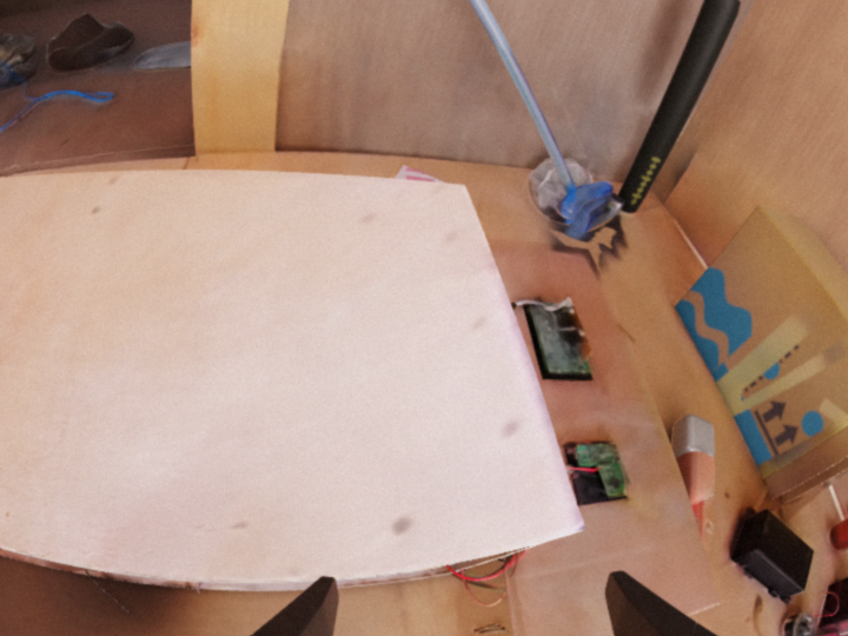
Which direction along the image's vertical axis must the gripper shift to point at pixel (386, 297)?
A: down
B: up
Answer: B
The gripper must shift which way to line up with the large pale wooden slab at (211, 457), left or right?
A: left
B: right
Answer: A
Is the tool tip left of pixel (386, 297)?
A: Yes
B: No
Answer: B
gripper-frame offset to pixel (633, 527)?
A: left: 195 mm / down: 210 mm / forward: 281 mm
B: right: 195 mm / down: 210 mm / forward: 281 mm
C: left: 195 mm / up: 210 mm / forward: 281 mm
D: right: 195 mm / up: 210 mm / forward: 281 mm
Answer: B
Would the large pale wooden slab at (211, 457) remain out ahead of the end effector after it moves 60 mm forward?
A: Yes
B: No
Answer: A
